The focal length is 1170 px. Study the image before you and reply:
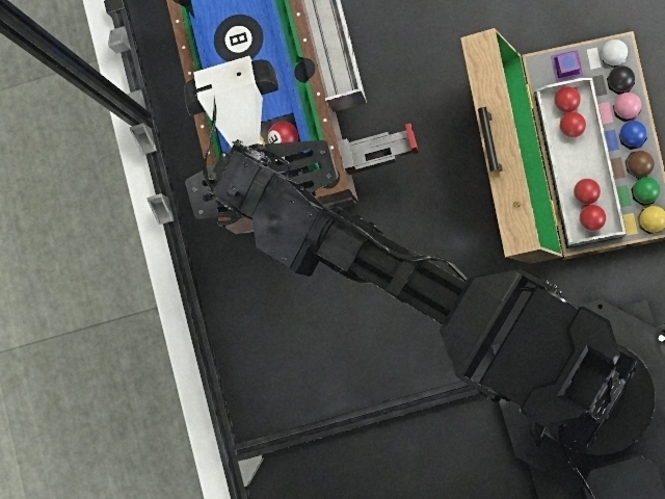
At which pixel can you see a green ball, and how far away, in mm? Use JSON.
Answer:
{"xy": [649, 191], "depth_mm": 1306}

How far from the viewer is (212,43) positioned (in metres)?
1.29

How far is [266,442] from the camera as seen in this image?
138.2 cm

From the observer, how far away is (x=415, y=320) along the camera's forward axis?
54.55 inches

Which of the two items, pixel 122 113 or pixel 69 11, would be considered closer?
pixel 122 113

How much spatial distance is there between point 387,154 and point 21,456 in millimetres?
1198

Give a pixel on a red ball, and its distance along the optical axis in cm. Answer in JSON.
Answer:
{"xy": [587, 188], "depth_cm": 131.0}

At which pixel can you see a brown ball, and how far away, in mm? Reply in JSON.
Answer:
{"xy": [644, 162], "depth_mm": 1310}

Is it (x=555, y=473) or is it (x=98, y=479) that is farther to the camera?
(x=98, y=479)

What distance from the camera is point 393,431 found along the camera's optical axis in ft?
4.51

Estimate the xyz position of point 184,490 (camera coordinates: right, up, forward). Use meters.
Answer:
(-0.272, -0.443, 2.148)

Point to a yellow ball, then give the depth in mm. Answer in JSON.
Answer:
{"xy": [650, 222], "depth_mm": 1303}

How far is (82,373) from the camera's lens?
7.219ft

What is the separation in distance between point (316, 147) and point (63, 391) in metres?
1.20

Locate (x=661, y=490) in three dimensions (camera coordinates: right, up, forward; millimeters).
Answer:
(355, -260, 1260)

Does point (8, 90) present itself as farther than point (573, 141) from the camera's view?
Yes

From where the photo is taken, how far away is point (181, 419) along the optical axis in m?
2.16

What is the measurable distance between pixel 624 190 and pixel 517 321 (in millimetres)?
462

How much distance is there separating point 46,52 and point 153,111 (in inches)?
13.71

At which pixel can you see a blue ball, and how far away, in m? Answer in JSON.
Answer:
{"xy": [629, 137], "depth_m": 1.319}

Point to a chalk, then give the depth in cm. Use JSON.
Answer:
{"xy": [567, 60], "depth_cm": 134.3}

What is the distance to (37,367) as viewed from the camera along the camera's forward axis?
2.21 metres

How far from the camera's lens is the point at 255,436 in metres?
1.40
